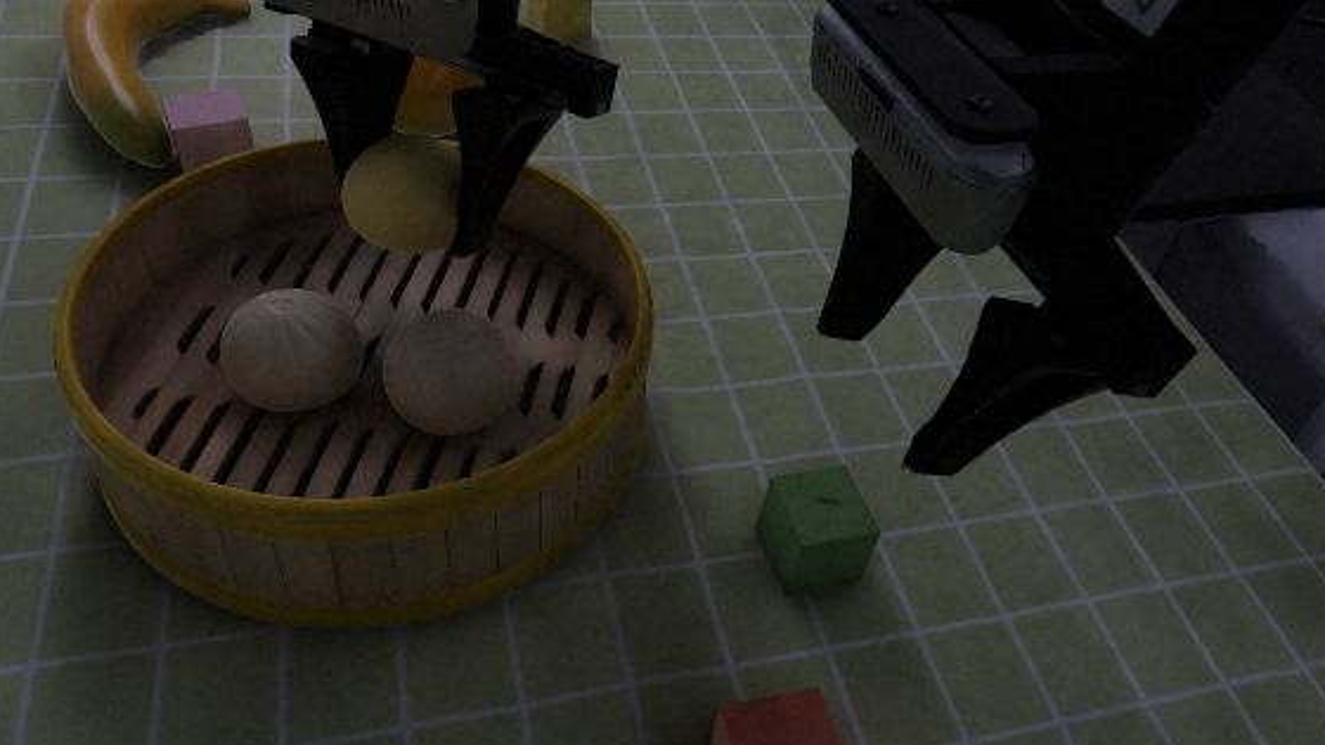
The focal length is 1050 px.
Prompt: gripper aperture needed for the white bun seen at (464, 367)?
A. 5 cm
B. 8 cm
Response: A

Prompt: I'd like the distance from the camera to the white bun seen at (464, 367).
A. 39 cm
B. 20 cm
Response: A

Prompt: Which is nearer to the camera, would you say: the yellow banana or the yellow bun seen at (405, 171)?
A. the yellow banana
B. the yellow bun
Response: B

